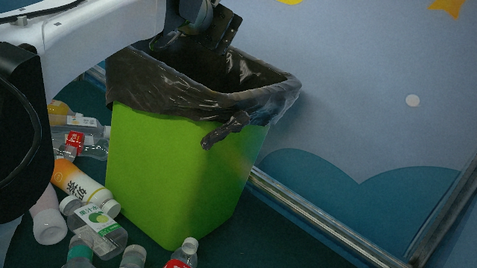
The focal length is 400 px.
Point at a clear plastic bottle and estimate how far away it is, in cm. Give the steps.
Pixel: (90, 220)
Endpoints: (67, 204), (122, 252)
Size in pixels = √((122 − 67)² + (252 − 204)²) = 73 px
Physical size ≈ 14.6 cm
Distance = focal length × physical size / size in pixels = 400 × 14.6 / 73 = 80.0 cm
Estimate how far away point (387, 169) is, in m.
0.86
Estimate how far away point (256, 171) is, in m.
1.01
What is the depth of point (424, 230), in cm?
82.9
